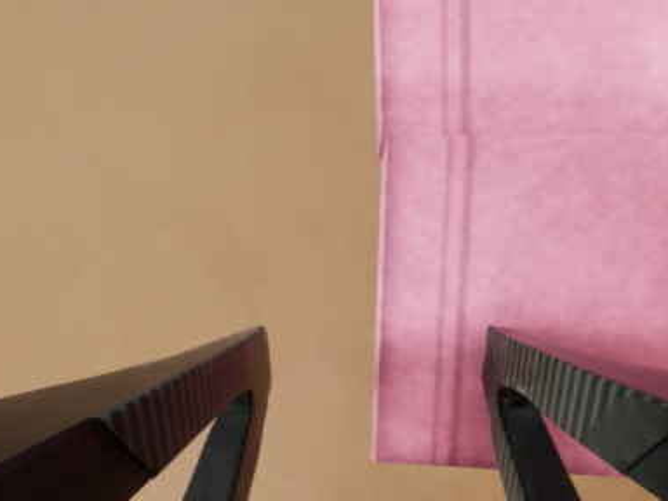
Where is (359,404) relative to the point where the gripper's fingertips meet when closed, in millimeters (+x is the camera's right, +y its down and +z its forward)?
(8, 82, 215)

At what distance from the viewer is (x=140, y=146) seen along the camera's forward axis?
320 mm

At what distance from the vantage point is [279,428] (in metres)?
0.304

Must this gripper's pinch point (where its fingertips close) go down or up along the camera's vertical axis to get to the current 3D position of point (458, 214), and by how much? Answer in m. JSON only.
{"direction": "up", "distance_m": 0.030}

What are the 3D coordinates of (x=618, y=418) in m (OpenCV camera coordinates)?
(0.031, 0.018, 0.048)

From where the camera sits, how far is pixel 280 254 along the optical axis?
0.324 metres

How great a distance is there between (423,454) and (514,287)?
44 millimetres

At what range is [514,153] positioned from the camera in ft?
0.324

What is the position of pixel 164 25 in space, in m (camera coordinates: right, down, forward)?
(-0.117, -0.157, 0.337)

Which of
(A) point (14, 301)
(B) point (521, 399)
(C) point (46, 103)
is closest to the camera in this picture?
(B) point (521, 399)

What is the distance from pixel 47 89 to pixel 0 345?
0.530 ft

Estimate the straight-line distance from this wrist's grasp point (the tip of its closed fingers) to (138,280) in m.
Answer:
0.244

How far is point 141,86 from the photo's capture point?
0.327 metres

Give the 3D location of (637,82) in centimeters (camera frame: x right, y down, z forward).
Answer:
(6.3, -3.5, 9.4)

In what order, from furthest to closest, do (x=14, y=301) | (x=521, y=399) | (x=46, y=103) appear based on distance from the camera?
(x=46, y=103)
(x=14, y=301)
(x=521, y=399)

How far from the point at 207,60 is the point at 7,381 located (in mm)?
238

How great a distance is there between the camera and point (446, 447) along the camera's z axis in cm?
10.7

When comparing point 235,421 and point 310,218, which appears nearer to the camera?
point 235,421

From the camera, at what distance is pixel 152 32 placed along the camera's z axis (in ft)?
1.097

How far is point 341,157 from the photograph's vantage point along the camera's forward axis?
344 mm

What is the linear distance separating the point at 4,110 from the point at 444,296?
32.4 cm

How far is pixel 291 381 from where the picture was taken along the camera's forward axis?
311 millimetres

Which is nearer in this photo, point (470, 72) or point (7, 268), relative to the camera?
point (470, 72)

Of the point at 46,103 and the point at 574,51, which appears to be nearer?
the point at 574,51

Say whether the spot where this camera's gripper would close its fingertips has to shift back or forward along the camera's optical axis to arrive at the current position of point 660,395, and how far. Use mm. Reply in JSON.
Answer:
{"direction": "back", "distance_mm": 56}

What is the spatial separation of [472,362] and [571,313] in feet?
0.080

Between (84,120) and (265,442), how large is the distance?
238 mm
